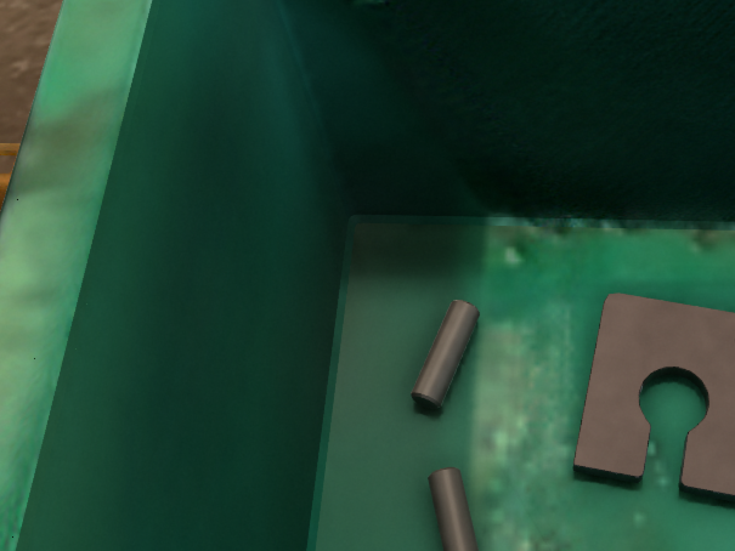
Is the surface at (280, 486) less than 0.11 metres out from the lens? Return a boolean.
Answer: false
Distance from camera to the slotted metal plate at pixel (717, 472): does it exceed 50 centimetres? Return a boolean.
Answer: false
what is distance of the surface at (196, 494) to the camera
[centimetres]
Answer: 20.9 centimetres
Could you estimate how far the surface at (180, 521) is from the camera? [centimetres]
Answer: 20.1 centimetres
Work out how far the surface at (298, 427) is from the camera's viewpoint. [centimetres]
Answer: 27.9 centimetres
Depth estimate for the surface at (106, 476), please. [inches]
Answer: 6.8 inches
